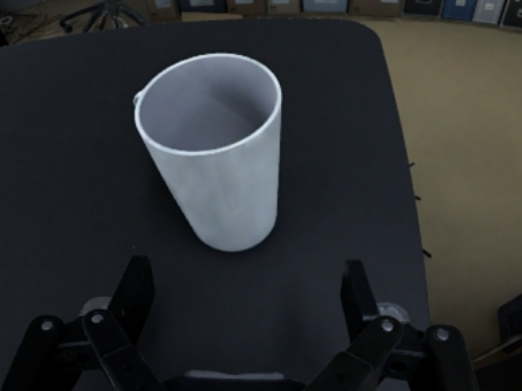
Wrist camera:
the white mug width across: 7.4 centimeters.
the white mug camera range: 26.8 centimeters.
